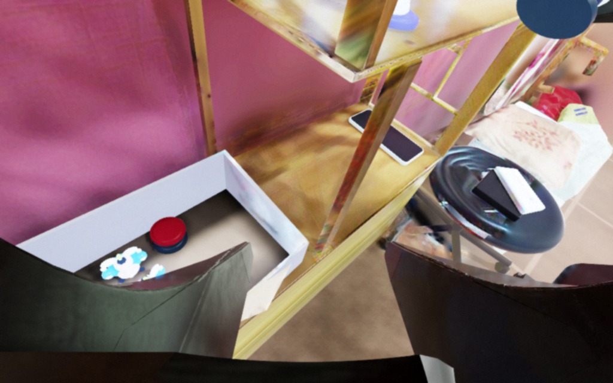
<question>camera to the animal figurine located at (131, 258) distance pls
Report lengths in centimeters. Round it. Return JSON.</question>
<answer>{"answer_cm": 33}</answer>
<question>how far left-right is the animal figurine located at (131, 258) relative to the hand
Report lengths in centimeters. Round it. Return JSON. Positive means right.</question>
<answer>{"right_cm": -22}</answer>
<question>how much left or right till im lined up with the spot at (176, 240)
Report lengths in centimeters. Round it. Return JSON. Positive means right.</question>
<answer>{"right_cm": -18}</answer>
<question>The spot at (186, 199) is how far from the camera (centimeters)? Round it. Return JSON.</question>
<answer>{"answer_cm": 40}</answer>
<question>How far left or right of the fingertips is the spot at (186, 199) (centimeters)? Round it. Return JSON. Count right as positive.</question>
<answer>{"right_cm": -18}</answer>
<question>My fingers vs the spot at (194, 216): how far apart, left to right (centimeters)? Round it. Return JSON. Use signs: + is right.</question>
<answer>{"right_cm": -18}</answer>
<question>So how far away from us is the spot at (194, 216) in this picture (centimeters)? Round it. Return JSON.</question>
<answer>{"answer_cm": 41}</answer>
